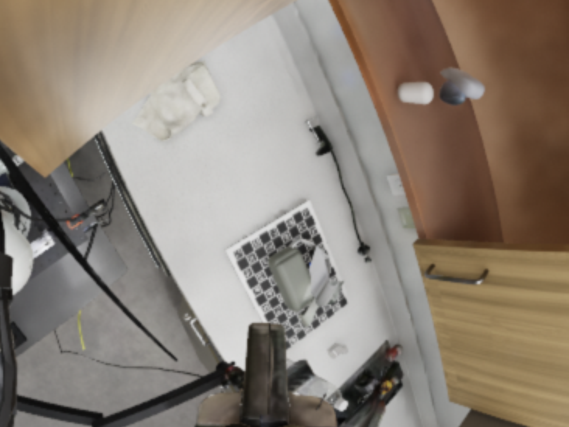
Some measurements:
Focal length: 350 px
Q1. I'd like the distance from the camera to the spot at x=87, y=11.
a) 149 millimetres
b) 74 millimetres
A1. b) 74 millimetres

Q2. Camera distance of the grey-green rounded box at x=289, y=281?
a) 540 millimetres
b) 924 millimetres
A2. b) 924 millimetres

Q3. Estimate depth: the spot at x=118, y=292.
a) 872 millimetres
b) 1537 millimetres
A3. b) 1537 millimetres

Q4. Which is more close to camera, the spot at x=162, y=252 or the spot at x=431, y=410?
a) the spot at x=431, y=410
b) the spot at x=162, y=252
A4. b) the spot at x=162, y=252

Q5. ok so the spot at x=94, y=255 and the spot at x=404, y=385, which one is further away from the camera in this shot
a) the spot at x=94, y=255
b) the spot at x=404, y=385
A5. b) the spot at x=404, y=385

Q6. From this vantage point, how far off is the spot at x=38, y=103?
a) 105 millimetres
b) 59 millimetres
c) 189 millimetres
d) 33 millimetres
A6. a) 105 millimetres

